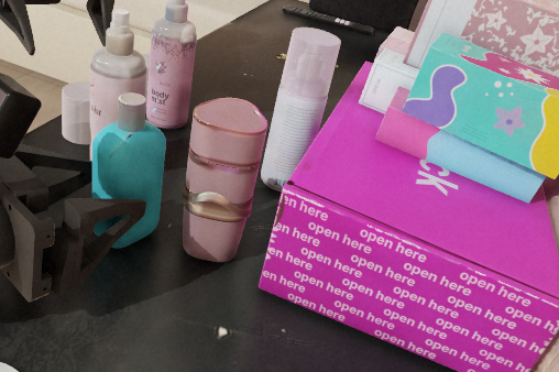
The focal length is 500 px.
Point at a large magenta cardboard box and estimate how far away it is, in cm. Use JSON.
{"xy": [445, 291], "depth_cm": 36.9}
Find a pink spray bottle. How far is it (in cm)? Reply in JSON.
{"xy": [175, 30], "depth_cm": 56.3}
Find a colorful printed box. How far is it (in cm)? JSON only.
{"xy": [470, 89], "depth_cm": 42.1}
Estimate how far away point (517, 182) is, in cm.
44.7
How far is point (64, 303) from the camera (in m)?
0.385
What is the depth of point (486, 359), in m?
0.384
